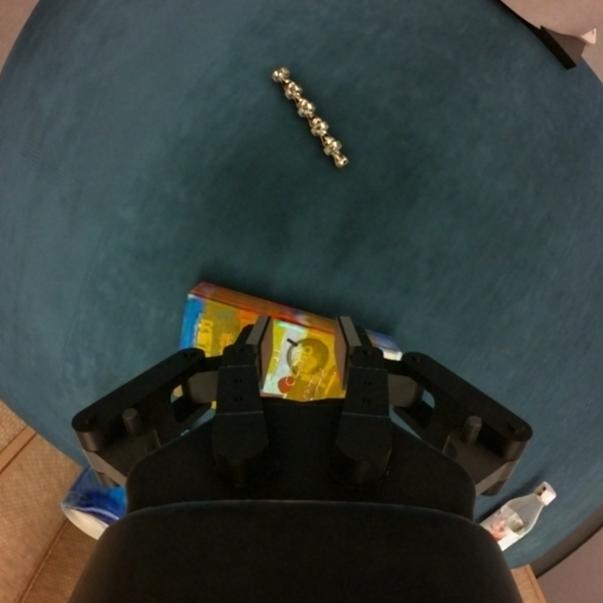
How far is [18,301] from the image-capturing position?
22.3cm

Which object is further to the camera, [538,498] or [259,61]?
[538,498]

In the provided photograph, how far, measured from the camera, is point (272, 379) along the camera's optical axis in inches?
8.07

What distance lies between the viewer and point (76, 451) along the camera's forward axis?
288 mm

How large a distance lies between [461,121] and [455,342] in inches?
6.87

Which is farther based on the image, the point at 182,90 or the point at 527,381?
the point at 527,381

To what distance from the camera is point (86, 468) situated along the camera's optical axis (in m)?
0.200

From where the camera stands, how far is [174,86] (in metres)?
0.168

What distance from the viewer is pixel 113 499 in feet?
0.604

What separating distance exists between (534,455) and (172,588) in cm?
45.1

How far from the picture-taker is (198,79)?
0.549ft

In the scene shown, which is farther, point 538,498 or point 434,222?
point 538,498

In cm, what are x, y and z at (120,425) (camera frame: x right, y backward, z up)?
(-5.2, -7.2, -3.6)

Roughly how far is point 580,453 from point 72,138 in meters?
0.750

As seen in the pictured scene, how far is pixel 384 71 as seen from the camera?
16.4 cm

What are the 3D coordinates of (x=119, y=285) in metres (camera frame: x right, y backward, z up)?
(-0.148, -0.216, 0.013)

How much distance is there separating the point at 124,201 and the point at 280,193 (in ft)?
0.395
